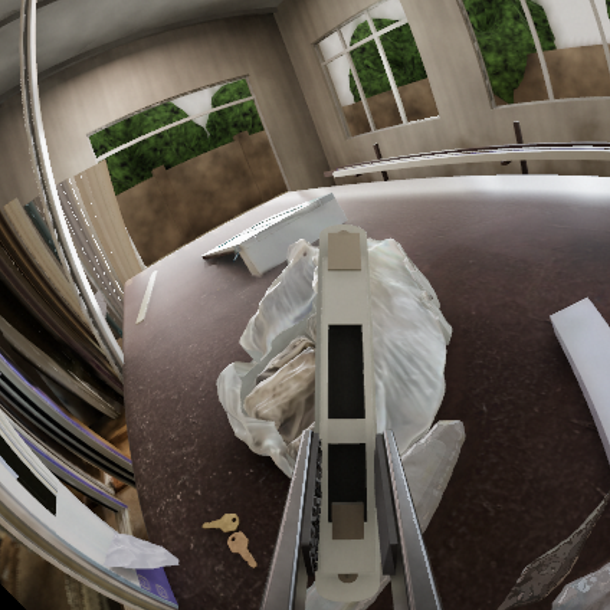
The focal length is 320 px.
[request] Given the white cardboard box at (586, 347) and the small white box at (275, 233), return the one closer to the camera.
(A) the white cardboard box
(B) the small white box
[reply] A
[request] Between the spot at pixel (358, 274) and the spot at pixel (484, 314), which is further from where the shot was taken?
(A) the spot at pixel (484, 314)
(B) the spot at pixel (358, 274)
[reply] A
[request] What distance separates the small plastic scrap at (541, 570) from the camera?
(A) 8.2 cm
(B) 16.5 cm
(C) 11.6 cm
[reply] C
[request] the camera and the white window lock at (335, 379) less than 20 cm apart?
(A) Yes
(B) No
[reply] A
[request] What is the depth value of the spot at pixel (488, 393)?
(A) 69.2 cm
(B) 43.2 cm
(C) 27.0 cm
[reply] C
